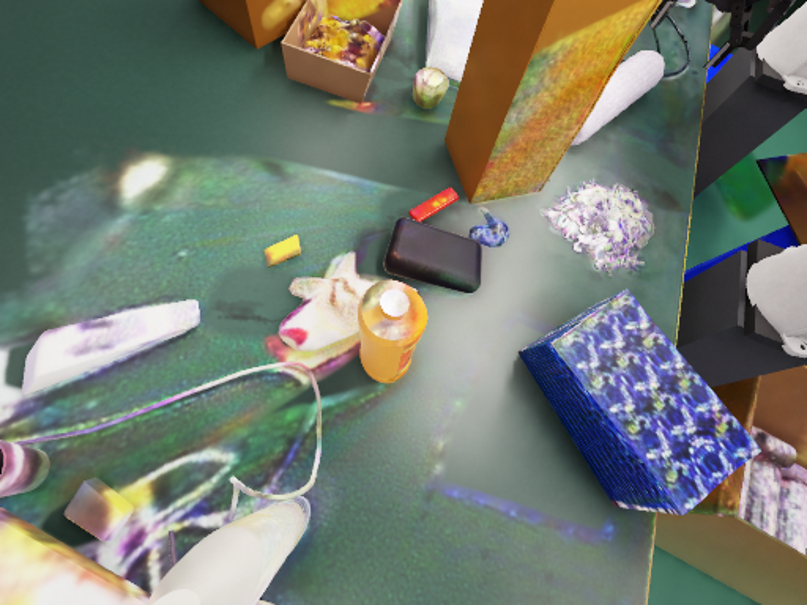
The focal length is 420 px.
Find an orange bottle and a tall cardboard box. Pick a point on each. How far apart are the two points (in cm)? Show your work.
Orange bottle: pixel (390, 363), depth ≈ 44.8 cm
Tall cardboard box: pixel (513, 115), depth ≈ 49.8 cm
Gap across the image ≈ 31.8 cm
Depth gap = 49.8 - 44.8 = 5.0 cm
Total distance = √(gap across the image² + depth gap²) = √(31.8² + 5.0²) = 32.2 cm
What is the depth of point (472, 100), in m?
0.572
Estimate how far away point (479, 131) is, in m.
0.569
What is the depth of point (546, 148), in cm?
57.8
